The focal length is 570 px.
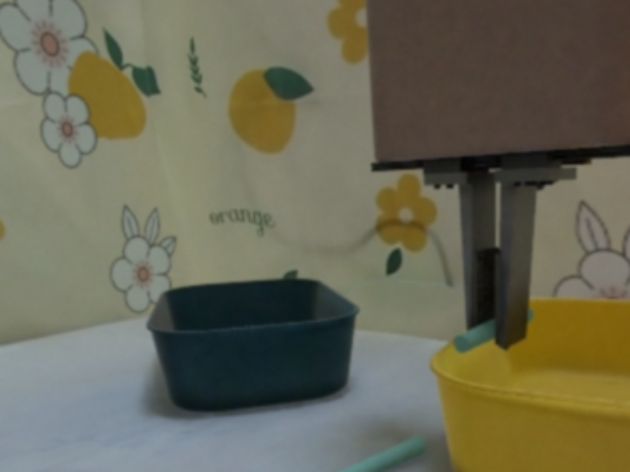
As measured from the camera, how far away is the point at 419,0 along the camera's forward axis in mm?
294

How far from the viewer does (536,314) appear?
0.455 meters

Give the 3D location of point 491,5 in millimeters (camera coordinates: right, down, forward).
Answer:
(80, -104, 267)

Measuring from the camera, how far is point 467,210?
0.976 ft

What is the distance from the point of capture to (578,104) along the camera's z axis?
242mm

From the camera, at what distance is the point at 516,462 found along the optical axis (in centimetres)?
25.0

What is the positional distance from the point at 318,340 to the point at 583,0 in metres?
0.269

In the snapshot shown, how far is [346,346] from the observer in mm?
434

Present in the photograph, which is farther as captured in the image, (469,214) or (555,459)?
(469,214)

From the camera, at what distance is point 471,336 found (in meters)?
0.279

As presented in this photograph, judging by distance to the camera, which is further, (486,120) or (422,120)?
(422,120)

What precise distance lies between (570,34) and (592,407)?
157 millimetres

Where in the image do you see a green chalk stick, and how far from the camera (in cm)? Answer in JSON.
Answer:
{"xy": [412, 445], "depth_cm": 31.7}

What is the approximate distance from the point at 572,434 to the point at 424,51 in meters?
0.196

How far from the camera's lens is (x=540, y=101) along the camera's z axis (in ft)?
0.834

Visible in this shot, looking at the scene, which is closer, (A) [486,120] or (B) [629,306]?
(A) [486,120]

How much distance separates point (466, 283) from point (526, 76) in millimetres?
106

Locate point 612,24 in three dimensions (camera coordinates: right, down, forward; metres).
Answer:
(0.120, -0.085, 0.232)

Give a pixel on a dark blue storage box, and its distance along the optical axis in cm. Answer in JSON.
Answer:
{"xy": [202, 365], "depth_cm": 40.2}
